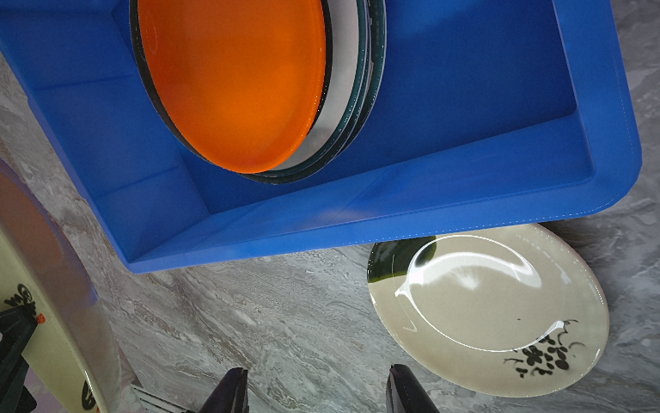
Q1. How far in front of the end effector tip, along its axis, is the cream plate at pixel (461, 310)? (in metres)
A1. 0.138

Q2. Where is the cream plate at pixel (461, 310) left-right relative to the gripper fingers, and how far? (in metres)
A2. right 0.103

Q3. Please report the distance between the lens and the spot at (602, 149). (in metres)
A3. 0.107

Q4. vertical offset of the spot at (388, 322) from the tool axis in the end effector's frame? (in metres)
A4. down 0.132

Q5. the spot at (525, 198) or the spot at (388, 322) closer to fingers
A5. spot at (525, 198)

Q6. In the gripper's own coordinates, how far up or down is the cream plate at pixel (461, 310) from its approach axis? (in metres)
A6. down 0.105

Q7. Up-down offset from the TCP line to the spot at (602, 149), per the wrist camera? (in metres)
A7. up 0.050

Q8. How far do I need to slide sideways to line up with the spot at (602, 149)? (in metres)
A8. right 0.085

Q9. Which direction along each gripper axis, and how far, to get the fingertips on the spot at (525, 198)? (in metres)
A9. right 0.071, up 0.030 and forward 0.048

